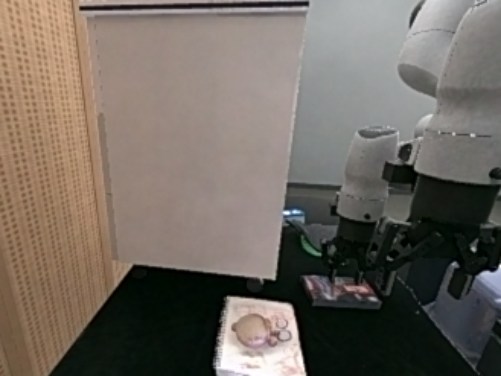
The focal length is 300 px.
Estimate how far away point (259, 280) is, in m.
0.686
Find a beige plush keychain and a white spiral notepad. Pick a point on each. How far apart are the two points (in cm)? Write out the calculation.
Beige plush keychain: pixel (247, 325), depth ≈ 53.1 cm
White spiral notepad: pixel (273, 360), depth ≈ 50.7 cm
Gap in the image plane ≈ 6.6 cm
Depth gap = 53.1 − 50.7 = 2.4 cm
Straight-line distance = √(gap in the image plane² + depth gap²) = √(6.6² + 2.4²) = 7.0 cm
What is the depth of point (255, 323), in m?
0.529
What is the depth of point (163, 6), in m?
0.506
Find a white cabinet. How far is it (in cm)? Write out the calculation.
Position in the image: (183, 201)
Edge pixels: (98, 143), (290, 143)
Size in the image = 290 − 98 = 192 px
True size ≈ 38.8 cm
Distance = focal length × true size / size in the image = 300 × 38.8 / 192 = 60.6 cm
